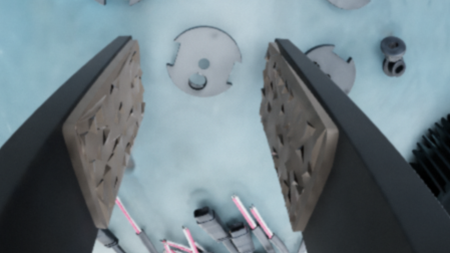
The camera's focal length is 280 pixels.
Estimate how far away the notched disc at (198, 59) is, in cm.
9.0
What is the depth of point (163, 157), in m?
0.113
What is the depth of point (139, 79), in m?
0.080
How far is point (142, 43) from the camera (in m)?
0.089
